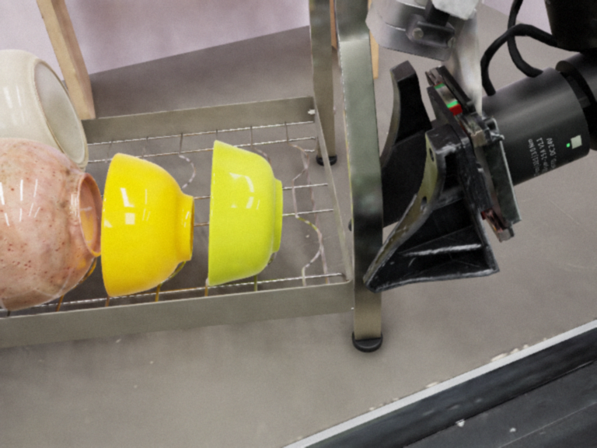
please estimate depth for the green bowl @ [255, 206]
1: 0.410 meters
2: 0.207 meters

1

Seen from the camera, which is farther off, the silver dish rack @ [359, 166] or the surface at [85, 252]?
1: the silver dish rack @ [359, 166]
2: the surface at [85, 252]

2

Depth reading at the surface at [547, 187]?
1: 0.271 meters
2: 1.291 meters
3: 0.592 meters
4: 0.124 meters

3

